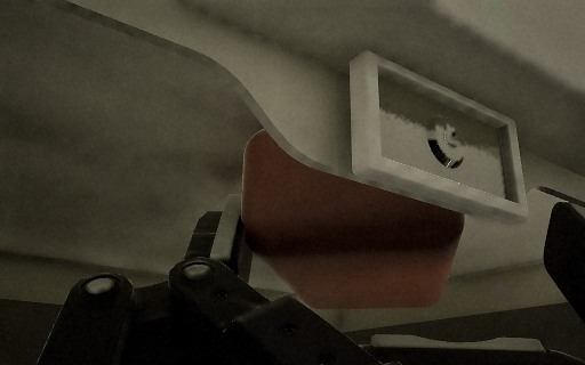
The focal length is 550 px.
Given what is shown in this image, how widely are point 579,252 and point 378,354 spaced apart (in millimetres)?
75

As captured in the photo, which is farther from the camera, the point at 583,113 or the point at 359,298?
the point at 359,298

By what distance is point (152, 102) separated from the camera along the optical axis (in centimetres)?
13.9

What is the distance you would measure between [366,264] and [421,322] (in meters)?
0.213

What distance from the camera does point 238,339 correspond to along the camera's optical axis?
0.092m

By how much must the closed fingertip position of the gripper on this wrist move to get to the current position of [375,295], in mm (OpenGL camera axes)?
(-3, -29, -14)

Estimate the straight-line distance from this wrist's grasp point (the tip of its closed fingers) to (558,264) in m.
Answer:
0.049

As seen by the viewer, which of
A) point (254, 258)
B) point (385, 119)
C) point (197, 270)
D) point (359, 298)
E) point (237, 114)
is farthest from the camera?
point (254, 258)

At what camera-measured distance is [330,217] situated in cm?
12.9

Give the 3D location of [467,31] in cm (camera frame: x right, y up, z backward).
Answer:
(1.5, 1.3, -4.9)

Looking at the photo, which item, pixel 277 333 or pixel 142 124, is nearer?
pixel 277 333

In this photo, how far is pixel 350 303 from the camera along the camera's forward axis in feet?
0.657

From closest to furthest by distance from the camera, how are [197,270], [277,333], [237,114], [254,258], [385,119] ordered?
[385,119], [277,333], [197,270], [237,114], [254,258]

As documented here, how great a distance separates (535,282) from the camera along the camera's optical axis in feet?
0.926

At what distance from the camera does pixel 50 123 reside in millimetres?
151

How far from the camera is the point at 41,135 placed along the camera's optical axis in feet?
0.515

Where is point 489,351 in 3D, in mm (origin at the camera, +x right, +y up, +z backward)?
(34, -29, -96)

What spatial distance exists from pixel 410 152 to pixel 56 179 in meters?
0.165

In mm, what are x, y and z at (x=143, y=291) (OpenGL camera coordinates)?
(-31, -23, -116)

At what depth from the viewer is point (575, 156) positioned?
0.073m

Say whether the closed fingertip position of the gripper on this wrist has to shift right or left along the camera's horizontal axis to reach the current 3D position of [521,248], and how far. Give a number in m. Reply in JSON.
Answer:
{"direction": "right", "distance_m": 0.078}

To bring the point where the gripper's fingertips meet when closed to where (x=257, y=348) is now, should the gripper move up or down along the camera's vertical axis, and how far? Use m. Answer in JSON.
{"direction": "down", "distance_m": 0.018}

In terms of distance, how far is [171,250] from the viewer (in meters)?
0.275

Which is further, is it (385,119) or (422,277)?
(422,277)

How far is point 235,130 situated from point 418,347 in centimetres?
8.0

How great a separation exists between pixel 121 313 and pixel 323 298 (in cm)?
10.0

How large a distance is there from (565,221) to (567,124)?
0.094 meters
